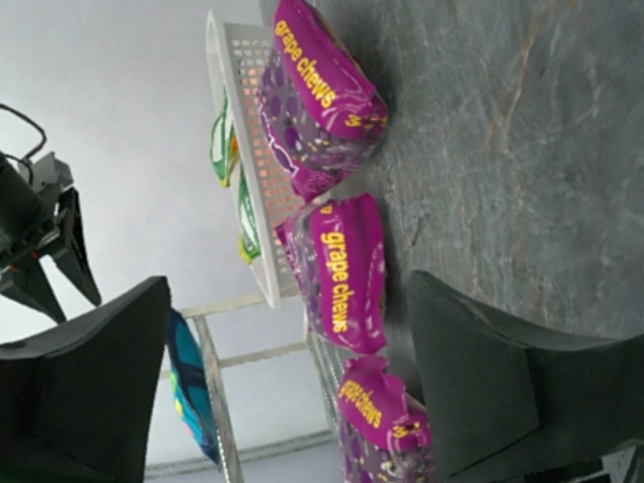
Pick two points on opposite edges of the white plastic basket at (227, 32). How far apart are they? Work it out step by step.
True span: about 31.1 cm
Edge pixels: (235, 23), (283, 289)
Apparent span = sqrt((283 - 235)^2 + (289 - 23)^2) = 270 px
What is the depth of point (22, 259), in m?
0.340
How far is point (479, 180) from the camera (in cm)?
21.7
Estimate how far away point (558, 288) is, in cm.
16.8
